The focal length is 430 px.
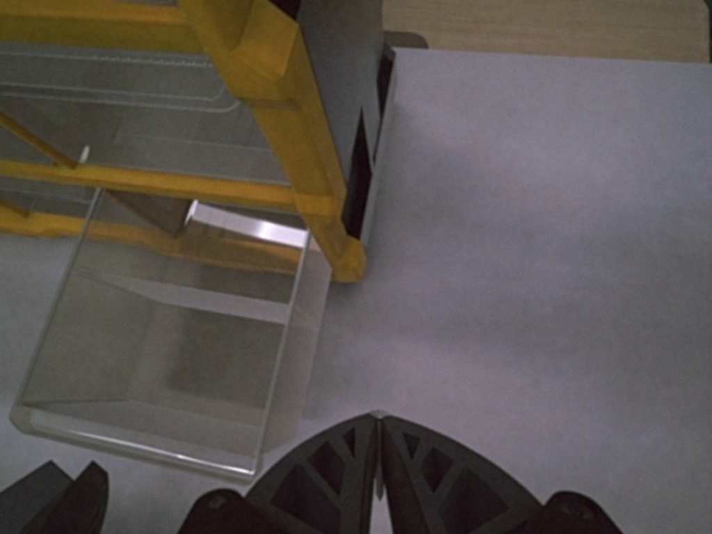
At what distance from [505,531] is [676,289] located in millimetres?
271

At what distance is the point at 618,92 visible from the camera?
0.32 meters

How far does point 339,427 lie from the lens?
111mm

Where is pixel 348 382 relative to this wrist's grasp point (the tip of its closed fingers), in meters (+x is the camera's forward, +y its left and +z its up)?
(0.154, 0.011, -0.020)

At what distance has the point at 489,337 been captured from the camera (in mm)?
275

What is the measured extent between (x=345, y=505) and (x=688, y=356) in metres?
0.27

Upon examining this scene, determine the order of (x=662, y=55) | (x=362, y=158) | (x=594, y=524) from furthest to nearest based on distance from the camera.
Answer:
(x=662, y=55), (x=362, y=158), (x=594, y=524)

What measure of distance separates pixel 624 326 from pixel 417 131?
0.642 ft

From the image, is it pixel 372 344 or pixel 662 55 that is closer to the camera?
pixel 372 344

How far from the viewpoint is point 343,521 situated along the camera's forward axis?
72 millimetres

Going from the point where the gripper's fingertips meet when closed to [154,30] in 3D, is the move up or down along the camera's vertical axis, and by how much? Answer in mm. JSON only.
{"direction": "up", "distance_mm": 111}

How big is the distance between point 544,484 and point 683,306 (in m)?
0.14

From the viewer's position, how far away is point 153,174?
200mm

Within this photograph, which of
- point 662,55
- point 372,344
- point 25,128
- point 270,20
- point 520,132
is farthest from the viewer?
point 662,55

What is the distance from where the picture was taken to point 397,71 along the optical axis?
1.131 ft

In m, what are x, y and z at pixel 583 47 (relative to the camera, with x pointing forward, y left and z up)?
(0.356, -0.190, 0.183)

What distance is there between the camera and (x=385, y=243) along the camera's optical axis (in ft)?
0.99

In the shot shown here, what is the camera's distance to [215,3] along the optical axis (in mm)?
84

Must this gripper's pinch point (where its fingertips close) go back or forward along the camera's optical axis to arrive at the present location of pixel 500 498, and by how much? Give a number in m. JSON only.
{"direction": "back", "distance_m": 0.046}

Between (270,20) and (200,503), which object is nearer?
(200,503)

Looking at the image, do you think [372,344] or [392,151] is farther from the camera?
[392,151]

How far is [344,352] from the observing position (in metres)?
0.28

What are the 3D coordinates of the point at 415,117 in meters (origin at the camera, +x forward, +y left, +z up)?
(0.330, -0.046, 0.116)

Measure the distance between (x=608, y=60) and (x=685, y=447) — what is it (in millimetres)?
273

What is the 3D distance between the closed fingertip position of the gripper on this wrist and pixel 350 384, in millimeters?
156

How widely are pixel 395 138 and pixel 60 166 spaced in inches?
8.54

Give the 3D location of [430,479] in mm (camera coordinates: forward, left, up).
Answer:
(97, -17, -48)
